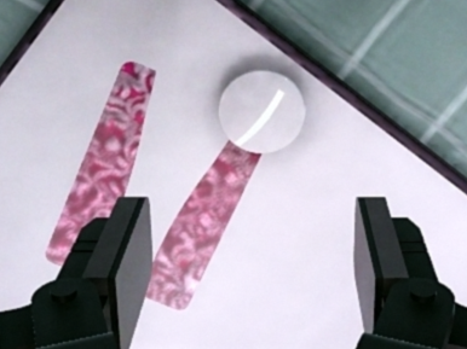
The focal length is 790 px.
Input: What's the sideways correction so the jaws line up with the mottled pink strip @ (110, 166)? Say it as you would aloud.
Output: Left: five centimetres
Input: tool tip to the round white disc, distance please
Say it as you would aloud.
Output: Eight centimetres
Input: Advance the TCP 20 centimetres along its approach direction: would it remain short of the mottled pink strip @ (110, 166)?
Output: No
